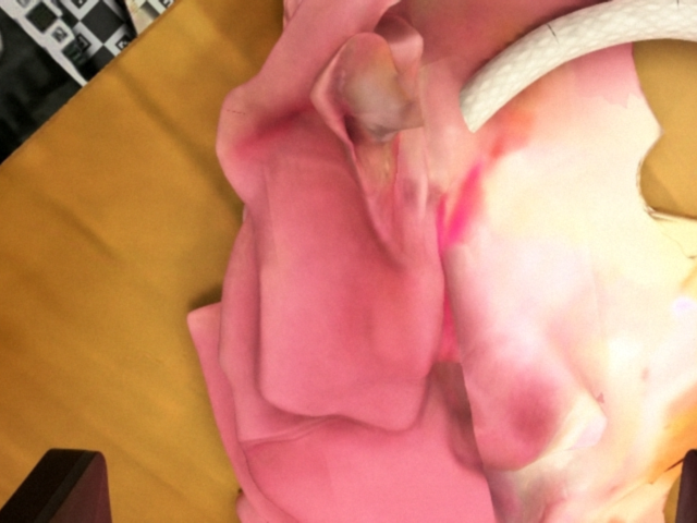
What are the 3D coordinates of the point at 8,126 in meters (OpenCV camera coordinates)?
(-0.449, -0.178, 1.160)

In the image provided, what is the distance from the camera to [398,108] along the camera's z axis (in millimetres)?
205

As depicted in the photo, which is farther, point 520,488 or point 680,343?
point 680,343

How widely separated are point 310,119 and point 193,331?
0.320ft

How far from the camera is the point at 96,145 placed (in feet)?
0.92

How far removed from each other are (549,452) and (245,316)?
105mm

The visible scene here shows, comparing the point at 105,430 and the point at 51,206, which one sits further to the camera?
the point at 105,430

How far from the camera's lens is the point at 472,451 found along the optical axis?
0.846 ft

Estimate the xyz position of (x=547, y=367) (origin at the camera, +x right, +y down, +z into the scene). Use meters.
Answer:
(0.062, 0.033, 0.272)

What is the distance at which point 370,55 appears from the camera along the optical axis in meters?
0.20

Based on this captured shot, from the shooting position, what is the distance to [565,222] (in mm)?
286

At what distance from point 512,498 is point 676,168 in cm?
12.1

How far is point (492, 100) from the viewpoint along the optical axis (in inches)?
10.40

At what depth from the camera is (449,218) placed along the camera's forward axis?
268 millimetres

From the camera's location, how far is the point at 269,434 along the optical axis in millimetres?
243

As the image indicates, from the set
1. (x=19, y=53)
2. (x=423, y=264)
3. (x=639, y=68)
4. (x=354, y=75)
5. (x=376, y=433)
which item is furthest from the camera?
(x=19, y=53)

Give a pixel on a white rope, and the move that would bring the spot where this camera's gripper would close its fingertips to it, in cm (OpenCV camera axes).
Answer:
(591, 25), offset (6.5, -10.1, 11.5)

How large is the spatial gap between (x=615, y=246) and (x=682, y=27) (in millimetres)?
72
